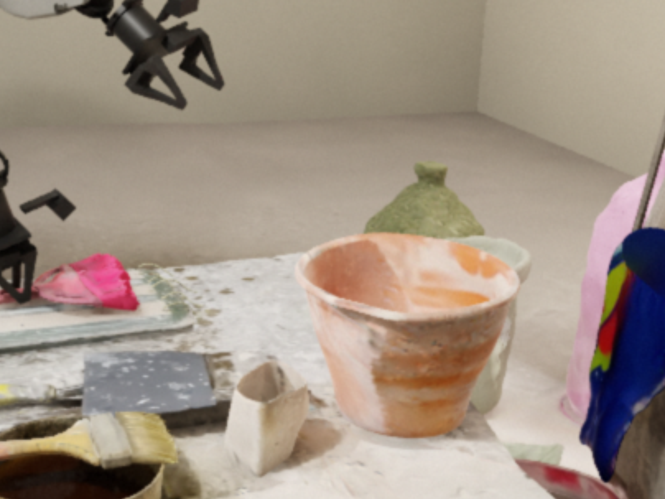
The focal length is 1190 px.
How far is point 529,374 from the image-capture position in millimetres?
3233

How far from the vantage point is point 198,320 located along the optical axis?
1585 millimetres

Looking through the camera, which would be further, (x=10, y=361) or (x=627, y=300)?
(x=627, y=300)

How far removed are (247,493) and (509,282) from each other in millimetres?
368

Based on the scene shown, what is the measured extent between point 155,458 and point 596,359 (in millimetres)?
893

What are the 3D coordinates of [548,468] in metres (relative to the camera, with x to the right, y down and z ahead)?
(0.359, 0.362, 2.006)

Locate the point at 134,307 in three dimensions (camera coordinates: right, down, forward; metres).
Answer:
(-0.256, 0.074, 1.536)

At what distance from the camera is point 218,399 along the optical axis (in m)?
1.295

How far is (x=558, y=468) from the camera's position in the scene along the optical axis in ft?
6.566

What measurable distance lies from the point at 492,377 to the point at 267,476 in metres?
1.724

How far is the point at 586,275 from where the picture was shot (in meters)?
2.947

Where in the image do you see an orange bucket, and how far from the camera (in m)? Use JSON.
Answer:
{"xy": [402, 376], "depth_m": 1.247}

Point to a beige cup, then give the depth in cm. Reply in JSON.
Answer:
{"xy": [275, 412], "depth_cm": 120.0}

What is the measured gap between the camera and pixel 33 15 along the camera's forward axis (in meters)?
1.673

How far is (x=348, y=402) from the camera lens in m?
1.310

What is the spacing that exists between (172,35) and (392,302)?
506 mm

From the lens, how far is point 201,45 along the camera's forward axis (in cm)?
166.3
